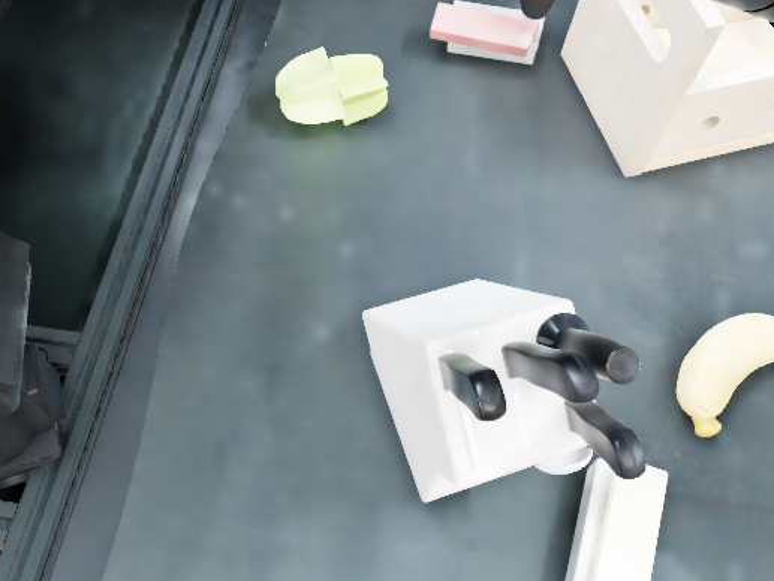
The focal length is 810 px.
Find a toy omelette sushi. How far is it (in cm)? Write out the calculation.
Position in the image: (611, 532)
Edge pixels: (575, 530), (655, 546)
Apparent size = sqrt((655 - 575)**2 + (546 - 530)**2) = 82 px
Actual size ~ 4.1 cm
Distance from the camera = focal length * actual size / apparent size = 810 * 4.1 / 82 = 40.5 cm
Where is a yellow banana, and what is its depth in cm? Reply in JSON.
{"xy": [747, 343], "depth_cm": 46.1}
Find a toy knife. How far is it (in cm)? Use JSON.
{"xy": [631, 466], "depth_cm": 29.6}
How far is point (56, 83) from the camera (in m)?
0.563
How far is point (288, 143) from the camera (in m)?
0.549
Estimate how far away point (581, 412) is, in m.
0.329
